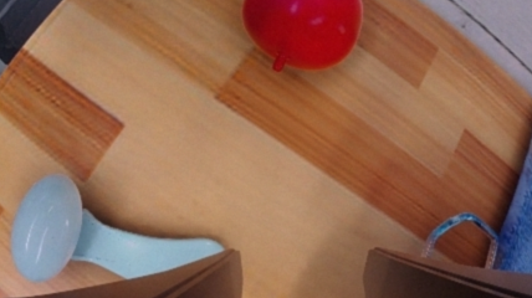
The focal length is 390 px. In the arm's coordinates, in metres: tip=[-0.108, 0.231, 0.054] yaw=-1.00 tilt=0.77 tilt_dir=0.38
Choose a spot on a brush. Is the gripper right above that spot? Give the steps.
Brush: pixel (46, 246)
Where the gripper would land: (266, 245)
Offset right in the picture ~ -0.078 m
Offset up in the picture ~ -0.001 m
Picture right, in the arm's axes = (cos(yaw), sin(yaw)) = (cos(-1.00), sin(-1.00)) = (0.540, -0.841)
Picture up, in the arm's axes = (-sin(yaw), cos(yaw)) = (0.841, 0.540)
Move = offset right * picture right + offset up * picture up = -0.078 * (0.540, -0.841) + (-0.001) * (0.841, 0.540) = (-0.043, 0.065) m
Target = tip + move = (-0.108, 0.231) + (-0.043, 0.065) = (-0.151, 0.296) m
Length of the move = sqrt((-0.043)**2 + 0.065**2) = 0.078 m
Lined up (within 0.02 m)? 0.078 >= 0.02, so no
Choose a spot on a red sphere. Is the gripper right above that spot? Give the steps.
Red sphere: pixel (300, 0)
Where the gripper would land: (266, 245)
Offset right in the picture ~ 0.003 m
Offset up in the picture ~ 0.081 m
Picture right, in the arm's axes = (cos(yaw), sin(yaw)) = (cos(-1.00), sin(-1.00)) = (0.540, -0.841)
Picture up, in the arm's axes = (-sin(yaw), cos(yaw)) = (0.841, 0.540)
Move = offset right * picture right + offset up * picture up = 0.003 * (0.540, -0.841) + 0.081 * (0.841, 0.540) = (0.070, 0.041) m
Target = tip + move = (-0.108, 0.231) + (0.070, 0.041) = (-0.038, 0.272) m
Length of the move = sqrt(0.070**2 + 0.041**2) = 0.081 m
Lined up (within 0.02 m)? 0.081 >= 0.02, so no
